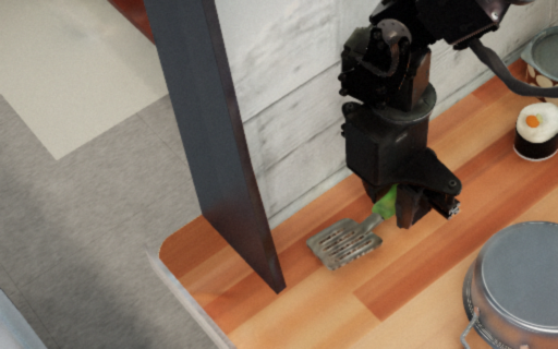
which one is more distant the green handled utensil at (x=383, y=206) or pixel (x=464, y=24) Answer: green handled utensil at (x=383, y=206)
which one is more distant pixel (x=156, y=288) or pixel (x=284, y=261) Answer: pixel (x=156, y=288)
which one is more distant pixel (x=1, y=196) or pixel (x=518, y=262) Answer: pixel (x=1, y=196)
Tell me how far into the scene pixel (x=533, y=178) sits, measured from the camera. (in cm) No need to be exact. Number only. Answer: 66
How far is pixel (x=531, y=261) from where the picture was taken (cm)? No need to be exact. Number only. Answer: 58
Straight-line distance, the green handled utensil at (x=383, y=206) to pixel (x=518, y=262) (cm)? No need to be exact. Number only. Answer: 9
